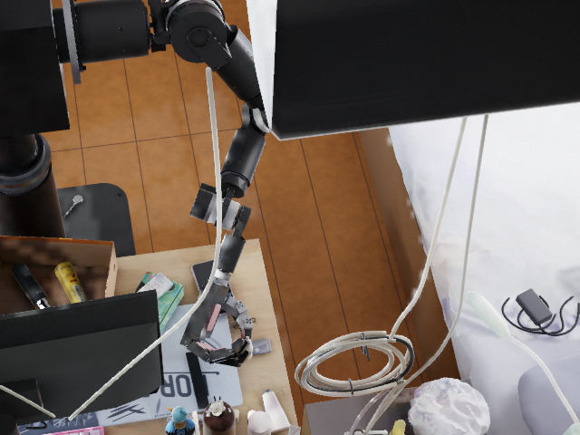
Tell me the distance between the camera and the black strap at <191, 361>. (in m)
around 2.97 meters

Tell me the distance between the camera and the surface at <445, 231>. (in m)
around 3.56 meters

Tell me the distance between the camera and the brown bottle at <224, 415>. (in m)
around 2.74 meters

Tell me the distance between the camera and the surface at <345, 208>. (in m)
around 4.17 meters

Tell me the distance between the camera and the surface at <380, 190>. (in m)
around 4.13 meters

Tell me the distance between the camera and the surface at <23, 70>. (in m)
around 2.62 meters

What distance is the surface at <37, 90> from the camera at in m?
around 2.68 meters

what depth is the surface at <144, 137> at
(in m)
around 4.32 meters

